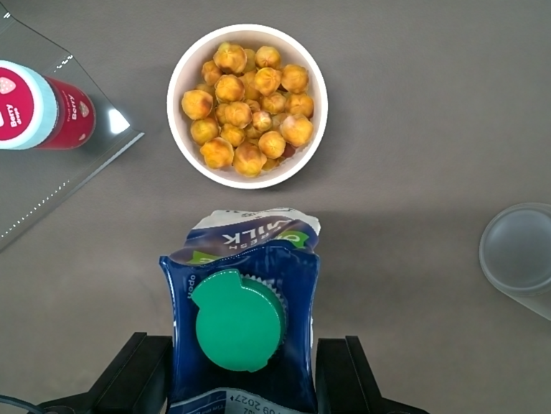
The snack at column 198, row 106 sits 31 centimetres from the camera.
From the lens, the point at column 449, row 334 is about 40 centimetres away.
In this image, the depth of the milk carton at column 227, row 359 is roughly 15 centimetres.
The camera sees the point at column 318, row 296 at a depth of 40 centimetres.
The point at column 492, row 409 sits 41 centimetres from the camera.
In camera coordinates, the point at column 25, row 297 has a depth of 40 centimetres.
